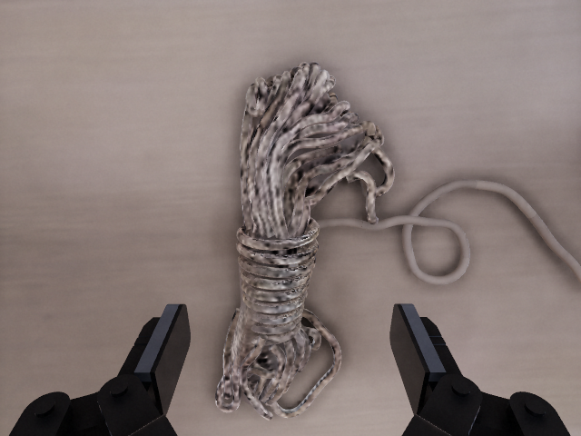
* **the point at (72, 267) camera depth:** 22.1 centimetres.
* **the point at (178, 119) depth:** 19.9 centimetres.
* **camera depth of the point at (434, 51):** 18.9 centimetres.
* **depth to the point at (385, 166):** 19.3 centimetres.
* **the point at (188, 61) depth:** 19.1 centimetres.
